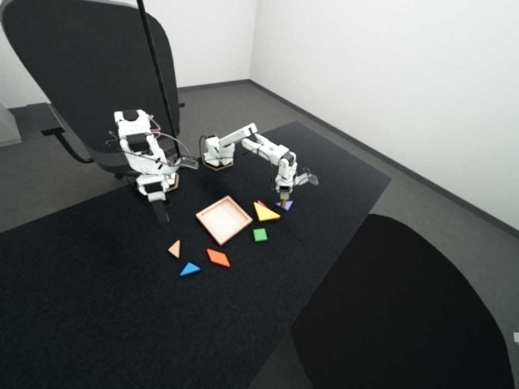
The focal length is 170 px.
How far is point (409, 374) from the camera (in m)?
0.494
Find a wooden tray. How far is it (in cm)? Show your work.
Pixel: (227, 219)
Endpoints: (208, 230), (239, 206)
Apparent size = √((239 − 208)² + (230 − 206)²) = 39 px
True size ≈ 12.4 cm
Distance = focal length × true size ÷ apparent size = 170 × 12.4 ÷ 39 = 54.1 cm
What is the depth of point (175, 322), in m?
0.351
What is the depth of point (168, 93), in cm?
82.7
